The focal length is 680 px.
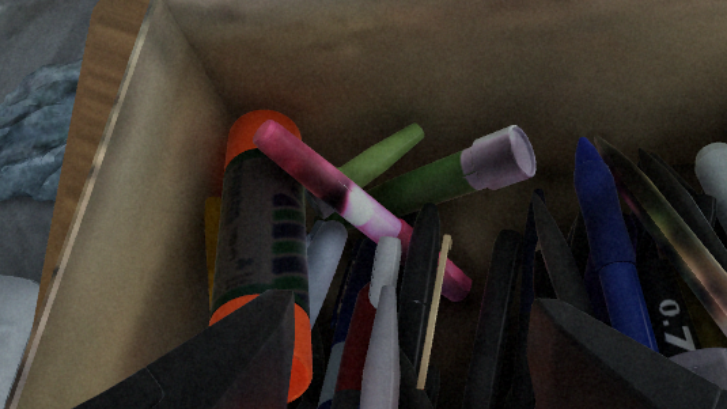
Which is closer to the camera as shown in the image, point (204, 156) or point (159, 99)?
point (159, 99)

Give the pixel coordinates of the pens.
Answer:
(510,165)

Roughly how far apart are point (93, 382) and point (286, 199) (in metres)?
0.072

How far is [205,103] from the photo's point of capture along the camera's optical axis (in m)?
0.223

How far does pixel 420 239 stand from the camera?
0.209m

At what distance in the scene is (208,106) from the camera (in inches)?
8.85

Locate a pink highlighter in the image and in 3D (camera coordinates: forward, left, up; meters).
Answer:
(296, 159), at (0.196, 0.019, 0.013)

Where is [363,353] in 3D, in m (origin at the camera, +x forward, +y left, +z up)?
(0.191, 0.000, -0.042)

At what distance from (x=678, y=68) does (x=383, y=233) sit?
0.338 ft

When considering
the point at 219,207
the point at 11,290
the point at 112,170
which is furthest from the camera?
the point at 11,290

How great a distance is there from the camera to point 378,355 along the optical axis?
0.179 metres

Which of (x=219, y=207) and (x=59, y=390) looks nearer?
(x=59, y=390)

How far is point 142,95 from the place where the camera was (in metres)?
0.185

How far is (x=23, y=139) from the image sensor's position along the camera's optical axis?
3.423 feet

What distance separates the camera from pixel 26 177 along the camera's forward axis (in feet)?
3.347

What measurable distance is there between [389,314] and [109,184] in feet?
0.266

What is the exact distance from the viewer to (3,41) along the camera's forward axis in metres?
1.293

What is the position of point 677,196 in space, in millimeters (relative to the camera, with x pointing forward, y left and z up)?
(188, -87, 2)

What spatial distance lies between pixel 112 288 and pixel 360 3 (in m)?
0.104
